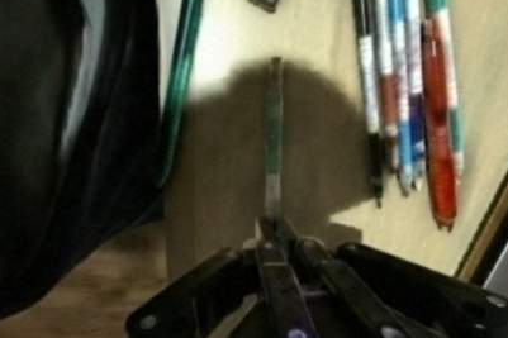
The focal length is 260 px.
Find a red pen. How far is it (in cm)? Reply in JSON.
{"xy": [437, 129], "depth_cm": 17.3}
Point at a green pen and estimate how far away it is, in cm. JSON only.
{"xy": [156, 165], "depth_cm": 17.7}
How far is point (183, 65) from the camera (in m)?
0.16
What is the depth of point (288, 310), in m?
0.08
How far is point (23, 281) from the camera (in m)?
0.15
